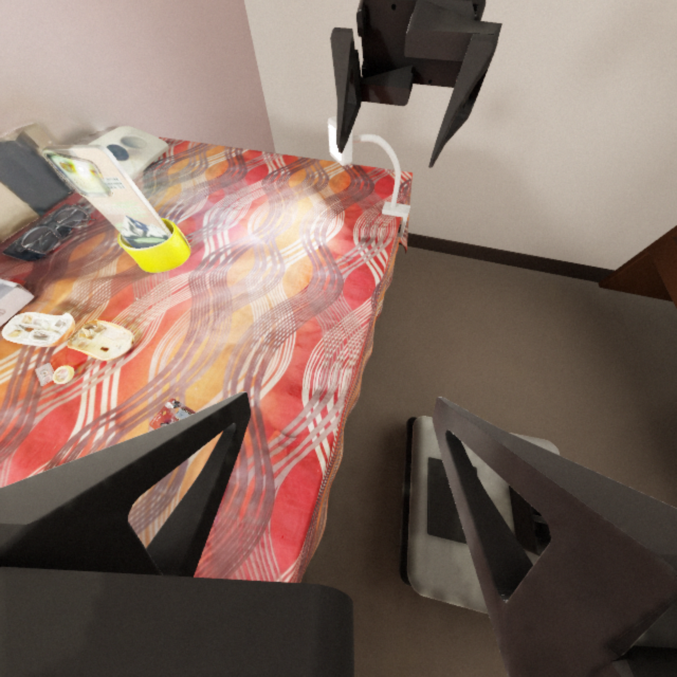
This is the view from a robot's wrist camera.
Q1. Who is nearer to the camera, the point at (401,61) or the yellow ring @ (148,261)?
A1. The point at (401,61)

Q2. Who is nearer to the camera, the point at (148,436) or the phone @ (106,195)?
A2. The point at (148,436)

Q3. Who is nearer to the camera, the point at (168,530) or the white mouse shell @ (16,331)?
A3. The point at (168,530)

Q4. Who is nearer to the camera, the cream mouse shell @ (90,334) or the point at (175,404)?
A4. The point at (175,404)

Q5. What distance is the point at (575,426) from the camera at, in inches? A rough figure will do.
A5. Around 38in

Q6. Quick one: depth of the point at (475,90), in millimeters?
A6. Around 213mm

